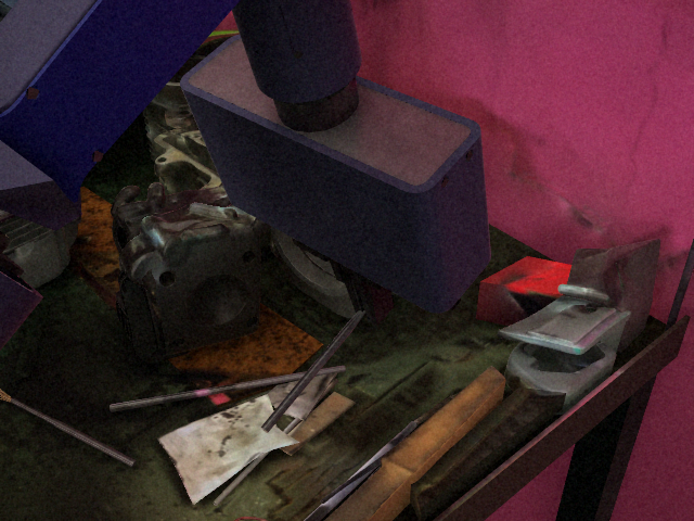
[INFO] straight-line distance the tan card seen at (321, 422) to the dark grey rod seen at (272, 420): 4.1in
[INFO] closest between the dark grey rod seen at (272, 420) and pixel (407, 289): pixel (407, 289)
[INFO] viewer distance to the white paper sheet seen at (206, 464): 20.6in
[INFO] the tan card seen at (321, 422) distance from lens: 21.7in
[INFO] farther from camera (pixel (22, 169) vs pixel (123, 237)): pixel (123, 237)
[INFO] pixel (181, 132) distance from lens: 28.3in
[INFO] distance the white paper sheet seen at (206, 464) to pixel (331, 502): 3.3in
